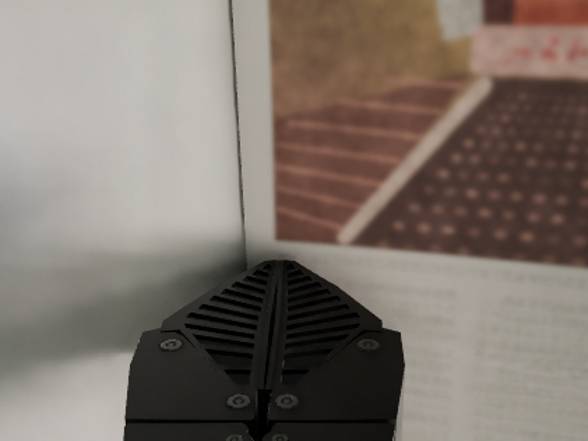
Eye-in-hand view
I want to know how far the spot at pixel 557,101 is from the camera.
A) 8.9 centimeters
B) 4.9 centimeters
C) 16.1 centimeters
C
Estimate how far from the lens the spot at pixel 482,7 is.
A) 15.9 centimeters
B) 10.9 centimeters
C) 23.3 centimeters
A
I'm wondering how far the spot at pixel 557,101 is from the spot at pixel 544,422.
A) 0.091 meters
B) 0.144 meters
A
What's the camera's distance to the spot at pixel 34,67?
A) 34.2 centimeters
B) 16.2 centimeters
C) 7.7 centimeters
B
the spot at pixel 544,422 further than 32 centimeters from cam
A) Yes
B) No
B
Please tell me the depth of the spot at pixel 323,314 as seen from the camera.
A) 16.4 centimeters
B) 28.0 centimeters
A
